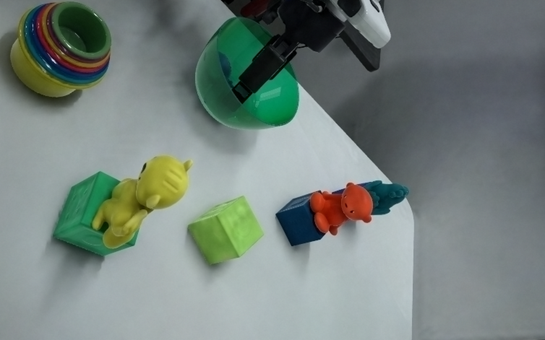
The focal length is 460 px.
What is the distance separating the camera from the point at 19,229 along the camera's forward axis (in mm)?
403

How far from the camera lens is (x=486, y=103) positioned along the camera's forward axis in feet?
3.522

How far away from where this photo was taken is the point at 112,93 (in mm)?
517

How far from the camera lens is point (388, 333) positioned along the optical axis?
0.801m

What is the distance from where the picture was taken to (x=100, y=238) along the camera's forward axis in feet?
1.363

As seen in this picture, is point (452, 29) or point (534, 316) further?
point (452, 29)

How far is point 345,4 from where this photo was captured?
496mm

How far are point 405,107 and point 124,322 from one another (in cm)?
100.8

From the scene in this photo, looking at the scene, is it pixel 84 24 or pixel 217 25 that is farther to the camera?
pixel 217 25

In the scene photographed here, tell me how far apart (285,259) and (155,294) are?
0.221m

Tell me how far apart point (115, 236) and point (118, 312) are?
0.106 meters

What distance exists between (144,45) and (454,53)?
37.71 inches

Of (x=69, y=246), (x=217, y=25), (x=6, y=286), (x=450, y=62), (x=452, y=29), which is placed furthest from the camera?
(x=452, y=29)

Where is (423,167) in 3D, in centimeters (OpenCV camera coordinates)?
(35.5, -0.5, 108.8)

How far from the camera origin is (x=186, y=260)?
1.728 ft

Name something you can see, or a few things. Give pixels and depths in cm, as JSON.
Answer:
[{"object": "green stacking cup", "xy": [89, 41], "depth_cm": 45.1}, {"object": "small yellow stacking cup", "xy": [83, 64], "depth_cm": 41.8}, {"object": "yellow toy animal", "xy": [137, 196], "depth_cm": 38.0}, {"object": "stacked striped cups", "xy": [24, 60], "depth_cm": 42.1}]

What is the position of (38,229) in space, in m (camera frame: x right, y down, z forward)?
(-0.209, 0.053, 0.415)

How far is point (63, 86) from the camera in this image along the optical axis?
441 millimetres
